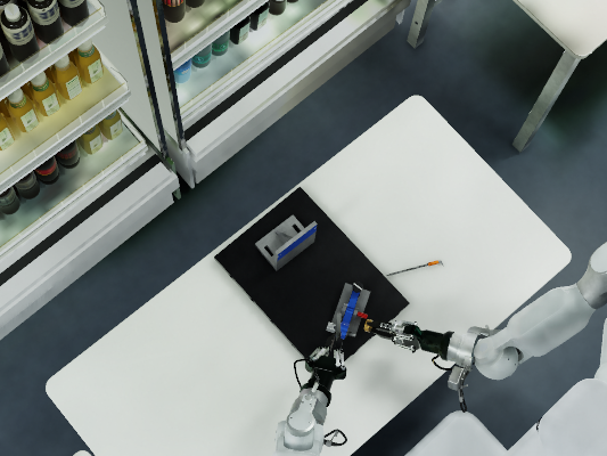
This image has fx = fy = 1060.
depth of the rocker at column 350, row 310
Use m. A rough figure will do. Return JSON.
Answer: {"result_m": 2.5}
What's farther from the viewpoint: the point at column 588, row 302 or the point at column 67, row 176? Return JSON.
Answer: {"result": "point at column 67, row 176"}
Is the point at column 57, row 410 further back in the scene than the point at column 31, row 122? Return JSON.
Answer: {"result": true}
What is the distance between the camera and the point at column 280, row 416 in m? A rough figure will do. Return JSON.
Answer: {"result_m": 2.5}
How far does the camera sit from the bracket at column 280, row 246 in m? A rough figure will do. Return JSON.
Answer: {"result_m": 2.6}
